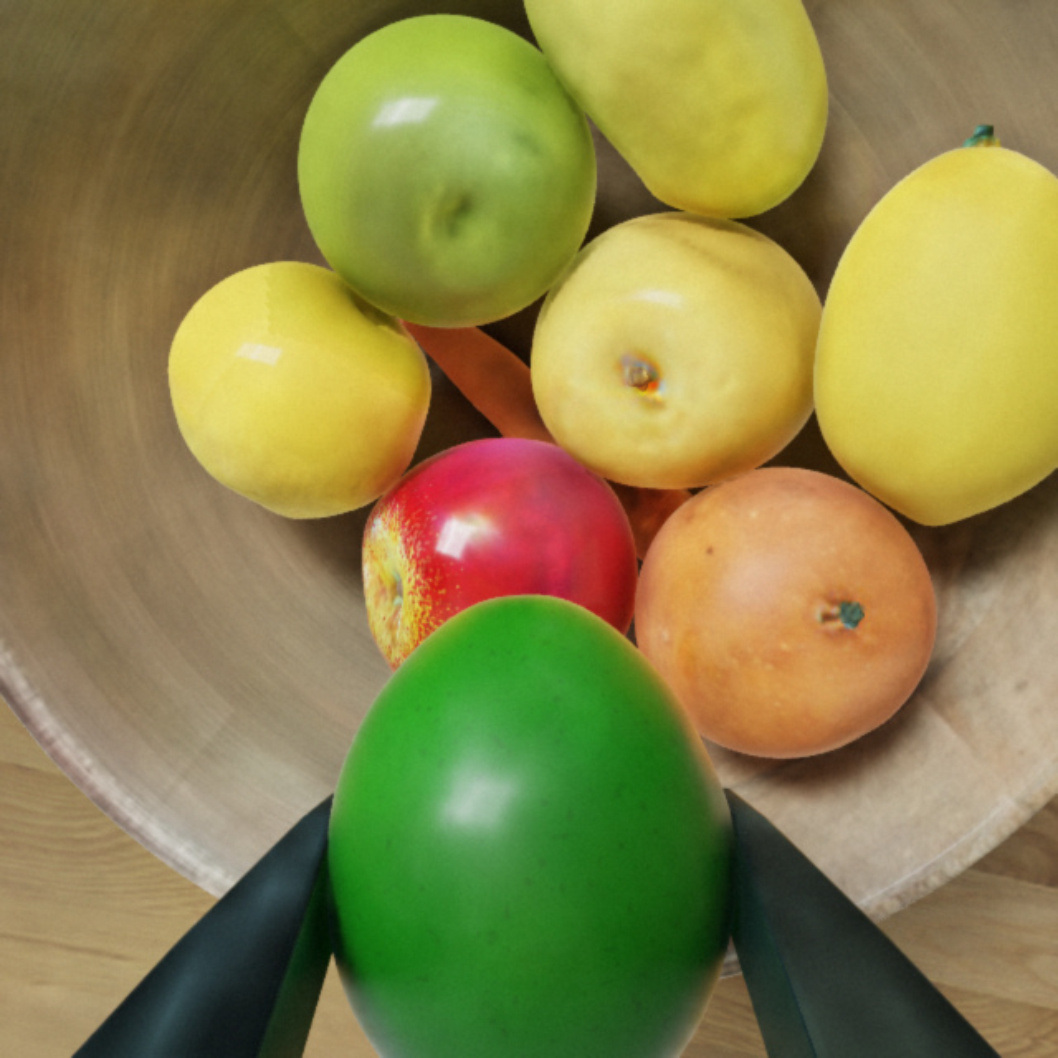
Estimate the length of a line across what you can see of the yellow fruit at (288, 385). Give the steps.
Real span ≈ 6.8 cm
Endpoints: (190, 311), (403, 472)
Span in the image = √((403 − 190)² + (472 − 311)²) = 267 px
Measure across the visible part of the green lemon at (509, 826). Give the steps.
Real span ≈ 6.1 cm
Endpoints: (329, 826), (732, 826)
Span in the image = 732 − 329 = 403 px
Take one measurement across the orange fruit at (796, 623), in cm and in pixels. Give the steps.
Real span ≈ 7.3 cm
Endpoints: (702, 490), (871, 730)
Span in the image = √((871 − 702)² + (730 − 490)²) = 294 px
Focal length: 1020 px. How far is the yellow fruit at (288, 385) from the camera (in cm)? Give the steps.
Depth = focal length × real span / span in the image = 1020 × 6.8 / 267 = 26.0 cm
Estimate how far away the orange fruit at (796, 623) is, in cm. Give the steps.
Depth = focal length × real span / span in the image = 1020 × 7.3 / 294 = 25.3 cm
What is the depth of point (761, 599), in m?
0.238
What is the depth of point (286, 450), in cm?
25.2
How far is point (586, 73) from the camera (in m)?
0.232
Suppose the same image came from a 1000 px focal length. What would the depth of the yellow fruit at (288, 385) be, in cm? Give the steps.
Depth = focal length × real span / span in the image = 1000 × 6.8 / 267 = 25.5 cm
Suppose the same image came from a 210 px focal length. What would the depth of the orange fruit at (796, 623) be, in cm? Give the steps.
Depth = focal length × real span / span in the image = 210 × 7.3 / 294 = 5.2 cm
